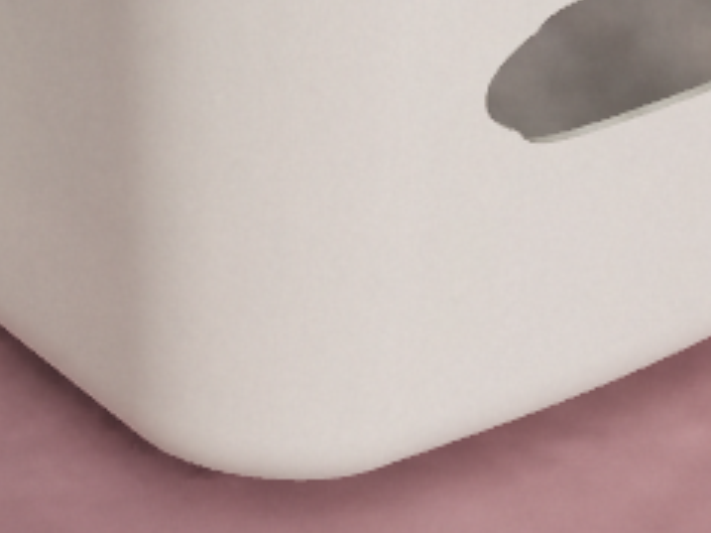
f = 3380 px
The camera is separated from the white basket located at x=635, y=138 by 51 cm.
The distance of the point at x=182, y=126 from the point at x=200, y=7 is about 2 cm.
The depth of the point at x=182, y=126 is 48 cm.
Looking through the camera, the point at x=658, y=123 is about 51 cm away.
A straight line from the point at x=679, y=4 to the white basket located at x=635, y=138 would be 11 cm long.
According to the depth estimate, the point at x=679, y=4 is 62 cm from the camera.
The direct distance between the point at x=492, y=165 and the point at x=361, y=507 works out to 6 cm.
